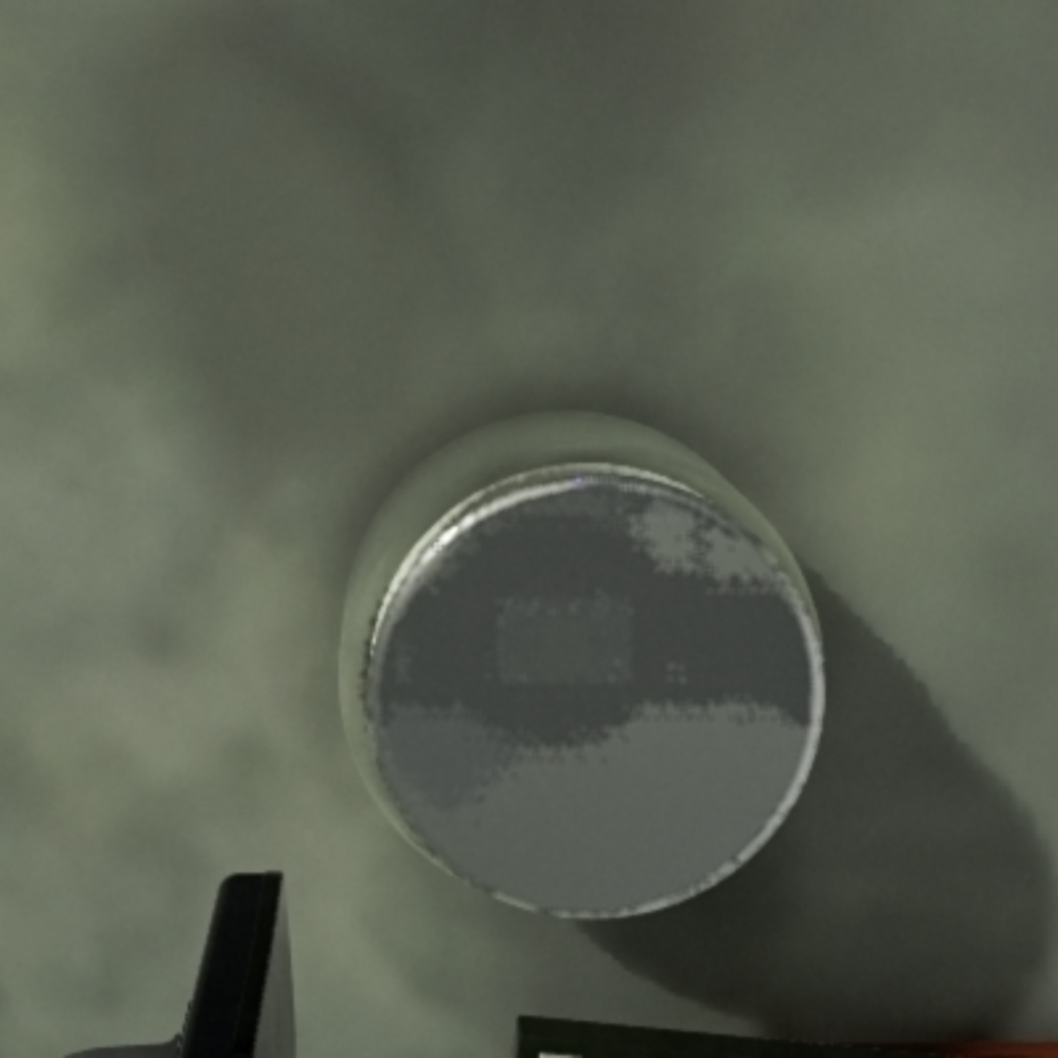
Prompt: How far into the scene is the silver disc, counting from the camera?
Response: about 21.3 centimeters

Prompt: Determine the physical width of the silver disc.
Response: about 6.3 centimeters

